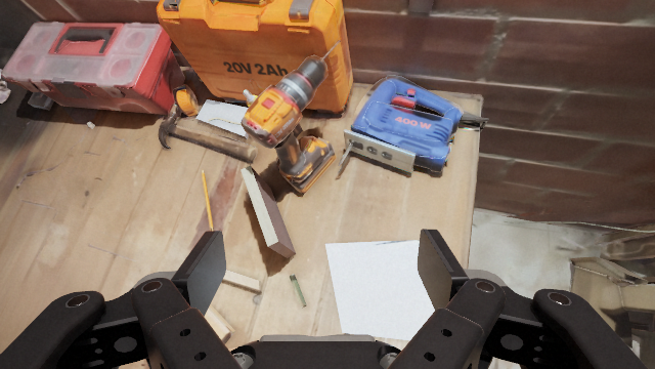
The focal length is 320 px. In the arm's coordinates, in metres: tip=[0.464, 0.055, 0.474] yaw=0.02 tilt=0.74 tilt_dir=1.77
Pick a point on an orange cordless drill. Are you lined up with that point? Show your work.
Orange cordless drill: pixel (274, 113)
Where the gripper would land if lowered vertically: (368, 294)
Gap right in the image ≈ -0.109 m
Gap up in the image ≈ 0.232 m
Image right, in the arm's axes = (cos(yaw), sin(yaw)) = (cos(0.02), sin(0.02)) = (1.000, 0.020)
Image up, in the arm's axes = (-sin(yaw), cos(yaw)) = (-0.020, 1.000)
Move = gap right * image right + gap up * image up = -0.109 * (1.000, 0.020) + 0.232 * (-0.020, 1.000) = (-0.114, 0.230) m
New position = tip + move = (0.464, 0.055) + (-0.114, 0.230) = (0.350, 0.285) m
Length of the move = sqrt((-0.114)^2 + 0.230^2) = 0.257 m
Lined up (within 0.02 m)? 0.257 >= 0.02, so no
